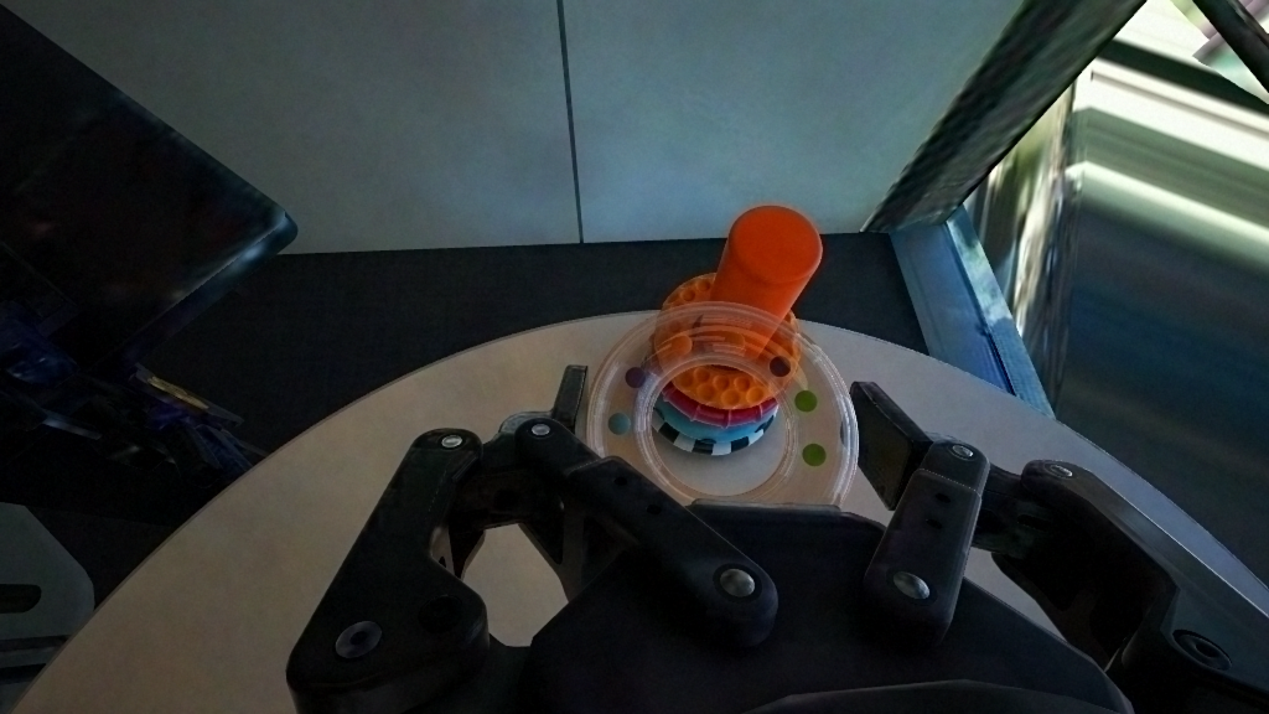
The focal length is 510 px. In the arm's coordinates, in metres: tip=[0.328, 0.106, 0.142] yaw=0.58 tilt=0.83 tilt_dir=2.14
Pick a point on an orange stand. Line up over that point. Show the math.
Orange stand: at (765, 258)
Spot straight below the gripper: (658, 485)
Error right in the picture ≈ 0.026 m
Error up in the picture ≈ 0.061 m
Picture right, in the arm's axes = (cos(yaw), sin(yaw)) = (cos(0.58), sin(0.58)) = (0.836, 0.548)
Picture up, in the arm's axes = (-sin(yaw), cos(yaw)) = (-0.548, 0.836)
Move = error right × picture right + error up × picture up = 0.026 × (0.836, 0.548) + 0.061 × (-0.548, 0.836) = (-0.012, 0.065) m
Target = tip + move = (0.328, 0.106) + (-0.012, 0.065) = (0.316, 0.171) m
Length of the move = √((-0.012)² + 0.065²) = 0.066 m
Lined up already (within 0.02 m)? 0.066 ≥ 0.02, so no
